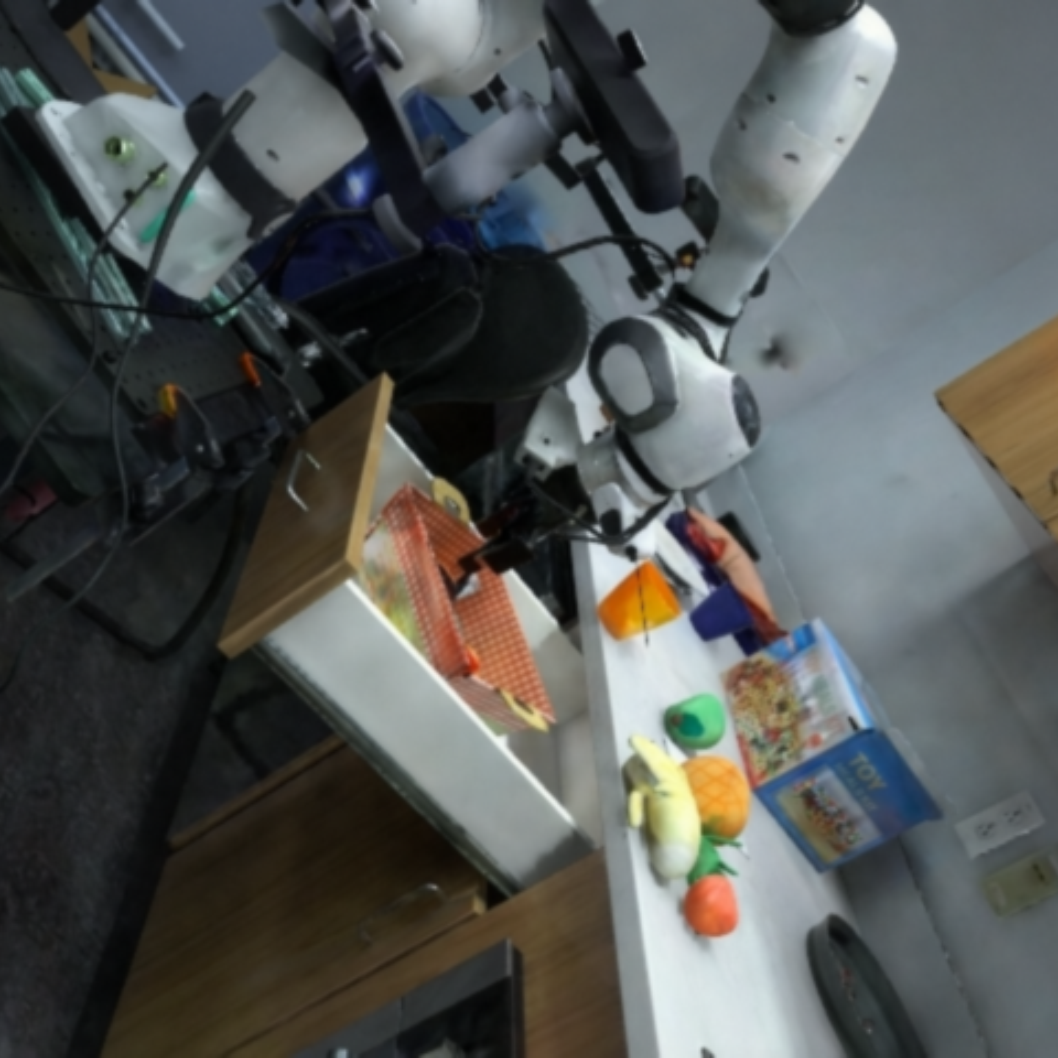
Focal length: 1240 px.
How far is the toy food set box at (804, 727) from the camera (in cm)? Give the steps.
True size: about 33.0 cm
Opposite edges: (753, 654), (883, 841)
Size in the image = sqrt((883 - 753)^2 + (841 - 654)^2) = 228 px
Depth = focal length * true size / size in the image = 1240 * 33.0 / 228 = 179.5 cm
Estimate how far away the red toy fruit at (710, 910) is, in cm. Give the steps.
True size: about 5.5 cm
Opposite edges: (710, 875), (710, 936)
Size in the image = 936 - 875 = 61 px
Depth = focal length * true size / size in the image = 1240 * 5.5 / 61 = 111.8 cm
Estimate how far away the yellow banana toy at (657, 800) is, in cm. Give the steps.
True size: about 14.3 cm
Opposite edges: (640, 736), (680, 879)
Size in the image = sqrt((680 - 640)^2 + (879 - 736)^2) = 148 px
Depth = focal length * true size / size in the image = 1240 * 14.3 / 148 = 119.8 cm
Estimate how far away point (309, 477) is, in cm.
132.0
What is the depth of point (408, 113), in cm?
302.2
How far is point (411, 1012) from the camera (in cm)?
115.6
